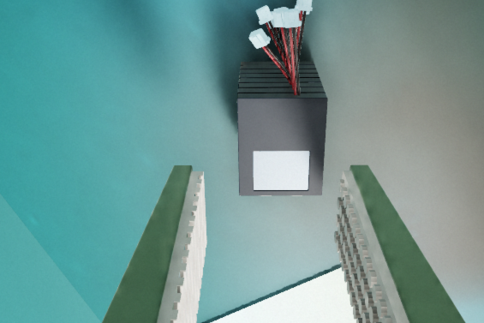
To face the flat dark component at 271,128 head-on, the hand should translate 0.1 cm right and 1.5 cm up.
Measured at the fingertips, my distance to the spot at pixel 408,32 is 8.1 cm.
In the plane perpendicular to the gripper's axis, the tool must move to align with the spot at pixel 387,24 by 3.9 cm right and 3.6 cm up.
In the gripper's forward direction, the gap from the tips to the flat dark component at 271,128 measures 1.9 cm.
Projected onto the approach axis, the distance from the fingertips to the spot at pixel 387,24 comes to 5.7 cm.
